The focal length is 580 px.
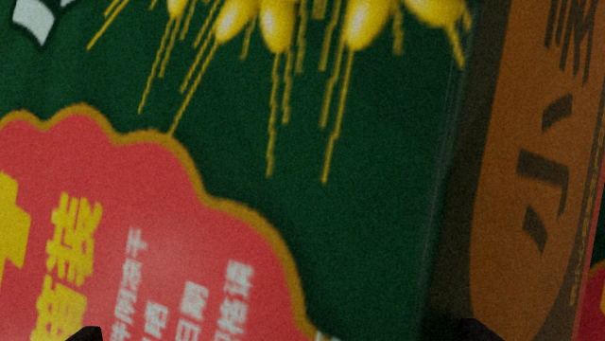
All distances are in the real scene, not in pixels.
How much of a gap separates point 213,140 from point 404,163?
0.05 m

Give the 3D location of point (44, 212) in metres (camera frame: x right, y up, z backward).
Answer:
(-0.078, -0.013, -0.175)

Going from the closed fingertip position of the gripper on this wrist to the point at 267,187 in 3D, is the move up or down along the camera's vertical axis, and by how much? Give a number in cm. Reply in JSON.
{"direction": "up", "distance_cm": 3.1}

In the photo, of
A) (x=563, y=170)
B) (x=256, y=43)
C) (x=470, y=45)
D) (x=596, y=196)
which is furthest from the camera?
(x=596, y=196)

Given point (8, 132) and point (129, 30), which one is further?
point (8, 132)

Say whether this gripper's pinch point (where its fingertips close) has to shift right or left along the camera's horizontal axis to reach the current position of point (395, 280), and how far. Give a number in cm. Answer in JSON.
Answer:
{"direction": "right", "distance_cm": 2.1}

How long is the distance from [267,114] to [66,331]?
8.9 centimetres

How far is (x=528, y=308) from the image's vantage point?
14.6cm

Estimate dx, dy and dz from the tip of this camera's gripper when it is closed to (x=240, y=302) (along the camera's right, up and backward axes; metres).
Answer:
(-0.009, 0.007, -0.009)

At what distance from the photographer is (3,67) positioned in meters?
0.20

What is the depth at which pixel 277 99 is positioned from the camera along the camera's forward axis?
12.4 centimetres

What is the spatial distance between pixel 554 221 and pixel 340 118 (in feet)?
0.24

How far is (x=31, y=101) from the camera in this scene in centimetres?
18.7

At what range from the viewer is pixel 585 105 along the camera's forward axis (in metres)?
0.16

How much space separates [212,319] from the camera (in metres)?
0.13

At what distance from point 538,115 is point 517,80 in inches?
0.66

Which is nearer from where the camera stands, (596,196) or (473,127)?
(473,127)

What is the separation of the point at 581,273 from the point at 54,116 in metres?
0.17

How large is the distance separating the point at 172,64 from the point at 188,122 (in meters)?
0.02

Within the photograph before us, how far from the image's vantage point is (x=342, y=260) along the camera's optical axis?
109 mm

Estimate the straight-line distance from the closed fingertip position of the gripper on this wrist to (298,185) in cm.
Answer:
3.2

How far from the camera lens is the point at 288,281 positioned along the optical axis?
116 mm

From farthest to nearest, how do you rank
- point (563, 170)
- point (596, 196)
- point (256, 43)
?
point (596, 196)
point (563, 170)
point (256, 43)

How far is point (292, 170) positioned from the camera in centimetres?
11.9

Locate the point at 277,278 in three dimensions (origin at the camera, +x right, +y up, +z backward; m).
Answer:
(-0.005, -0.022, -0.118)

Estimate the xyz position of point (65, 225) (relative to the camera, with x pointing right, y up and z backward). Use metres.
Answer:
(-0.069, -0.016, -0.167)
